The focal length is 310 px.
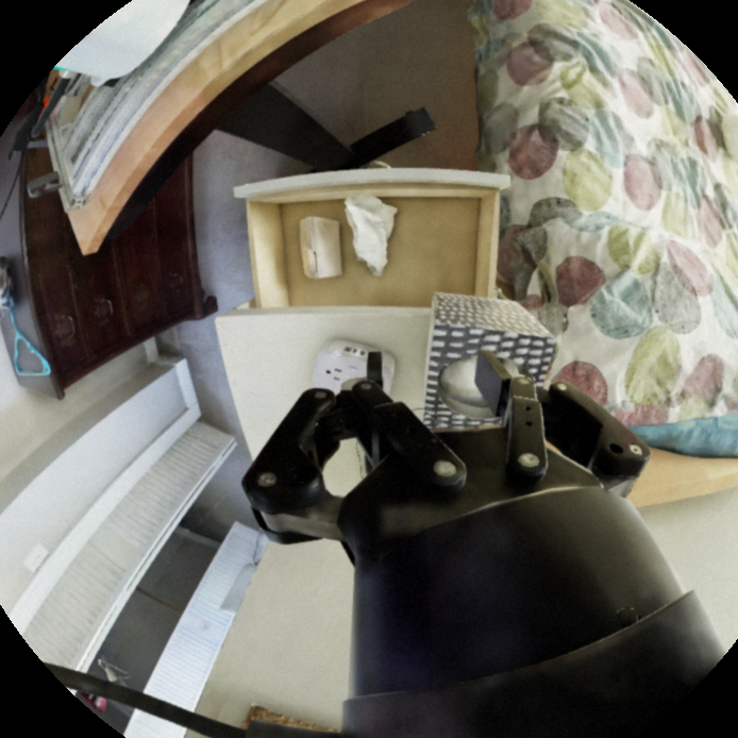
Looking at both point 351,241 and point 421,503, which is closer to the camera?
point 421,503

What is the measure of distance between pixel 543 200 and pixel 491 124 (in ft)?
0.813

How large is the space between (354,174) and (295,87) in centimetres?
89.6

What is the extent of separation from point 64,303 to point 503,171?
1133mm

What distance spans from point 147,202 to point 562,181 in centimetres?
76.4

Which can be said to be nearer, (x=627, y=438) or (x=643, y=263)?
(x=627, y=438)

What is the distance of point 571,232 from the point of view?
467 mm

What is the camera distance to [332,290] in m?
0.570

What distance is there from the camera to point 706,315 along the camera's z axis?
29.6cm

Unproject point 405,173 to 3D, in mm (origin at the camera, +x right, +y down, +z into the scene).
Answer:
(46, -254, 343)

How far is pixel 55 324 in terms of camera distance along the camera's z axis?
48.7 cm

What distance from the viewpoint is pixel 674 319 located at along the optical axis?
326 mm

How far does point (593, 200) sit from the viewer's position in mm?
455

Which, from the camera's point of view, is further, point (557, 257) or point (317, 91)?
point (317, 91)

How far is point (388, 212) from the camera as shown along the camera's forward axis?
471 millimetres

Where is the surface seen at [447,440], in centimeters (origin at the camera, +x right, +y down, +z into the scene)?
(2.6, 2.4, 9.7)

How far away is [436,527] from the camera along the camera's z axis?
0.047 meters

